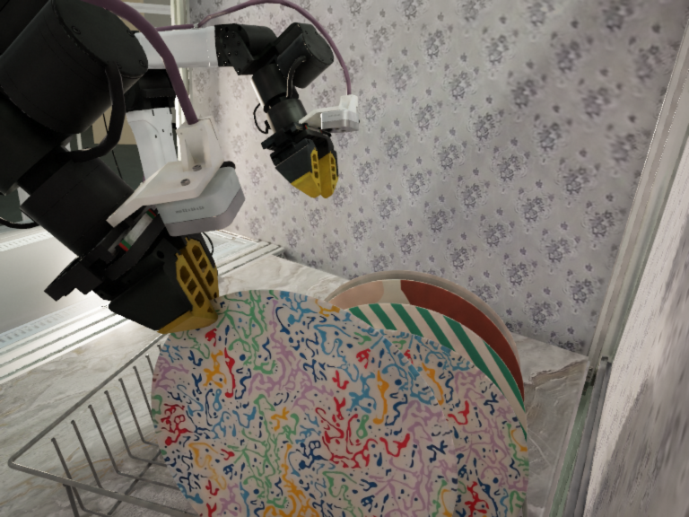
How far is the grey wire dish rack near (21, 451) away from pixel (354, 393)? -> I'd say 31.4 centimeters.
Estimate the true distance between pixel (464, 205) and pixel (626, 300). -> 32.7 centimeters
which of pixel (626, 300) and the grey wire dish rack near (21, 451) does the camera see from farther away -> Pixel (626, 300) is further.
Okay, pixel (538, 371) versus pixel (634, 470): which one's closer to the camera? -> Looks like pixel (634, 470).
